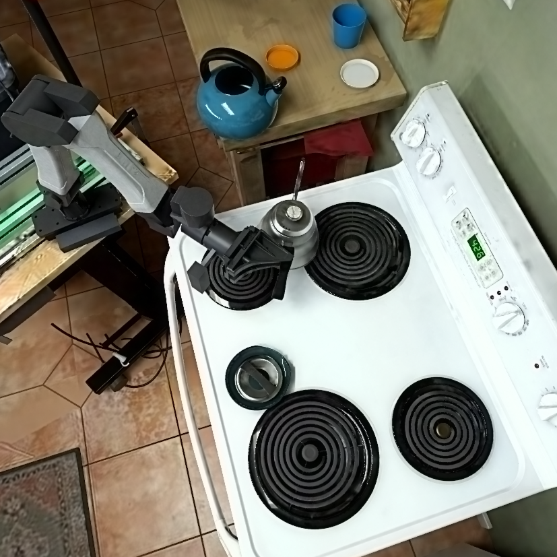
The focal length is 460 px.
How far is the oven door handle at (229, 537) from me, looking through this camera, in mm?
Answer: approx. 857 mm
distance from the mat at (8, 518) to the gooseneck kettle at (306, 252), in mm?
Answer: approx. 1536 mm
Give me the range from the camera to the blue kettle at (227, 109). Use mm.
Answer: approx. 1089 mm
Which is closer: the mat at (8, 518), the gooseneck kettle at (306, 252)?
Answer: the gooseneck kettle
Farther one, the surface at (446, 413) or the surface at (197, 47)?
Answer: the surface at (197, 47)
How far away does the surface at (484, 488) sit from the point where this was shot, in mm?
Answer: approx. 823 mm
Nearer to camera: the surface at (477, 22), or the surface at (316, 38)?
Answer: the surface at (477, 22)
